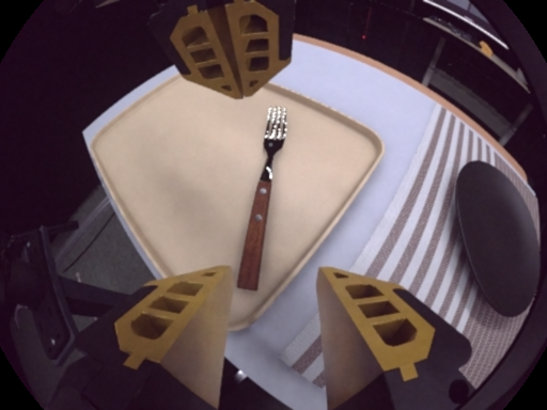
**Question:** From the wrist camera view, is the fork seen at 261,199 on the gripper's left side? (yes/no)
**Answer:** Yes

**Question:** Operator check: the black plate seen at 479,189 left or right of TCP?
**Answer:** right

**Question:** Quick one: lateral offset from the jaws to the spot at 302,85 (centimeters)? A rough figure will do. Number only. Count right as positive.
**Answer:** +4

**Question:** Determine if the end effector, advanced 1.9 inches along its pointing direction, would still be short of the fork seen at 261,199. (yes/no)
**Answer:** Yes

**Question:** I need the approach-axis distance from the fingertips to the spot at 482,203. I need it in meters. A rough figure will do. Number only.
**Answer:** 0.09

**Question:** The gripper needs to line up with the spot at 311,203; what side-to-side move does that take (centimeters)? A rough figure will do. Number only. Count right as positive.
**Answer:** +3

